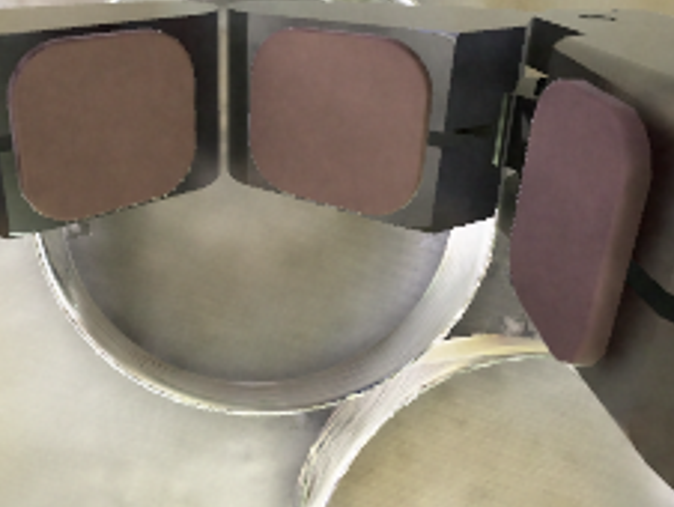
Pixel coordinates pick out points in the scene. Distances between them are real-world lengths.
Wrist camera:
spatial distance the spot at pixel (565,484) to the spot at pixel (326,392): 7.9 cm.
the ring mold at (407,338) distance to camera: 18.1 cm.
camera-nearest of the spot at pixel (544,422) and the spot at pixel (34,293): The spot at pixel (34,293).
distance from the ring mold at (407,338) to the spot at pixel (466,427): 3.6 cm.
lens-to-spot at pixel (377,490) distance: 19.5 cm.
